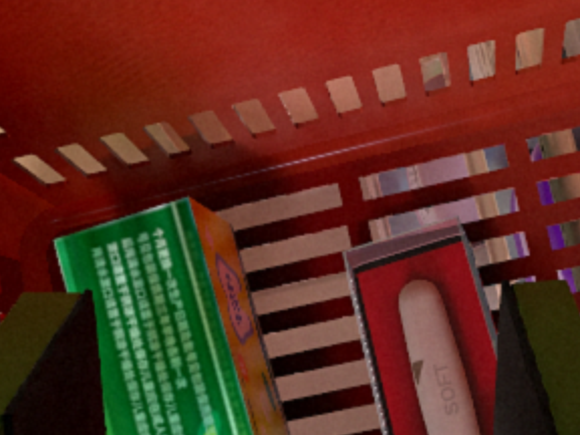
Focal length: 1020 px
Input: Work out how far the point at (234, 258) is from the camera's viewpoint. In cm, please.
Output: 33.4 cm
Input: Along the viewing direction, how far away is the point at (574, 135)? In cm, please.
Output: 57.5 cm
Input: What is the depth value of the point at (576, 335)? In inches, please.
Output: 4.5 in
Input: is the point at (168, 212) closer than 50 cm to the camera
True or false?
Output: true
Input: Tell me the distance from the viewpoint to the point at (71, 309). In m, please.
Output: 0.128 m
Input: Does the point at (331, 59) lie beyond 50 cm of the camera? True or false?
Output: false
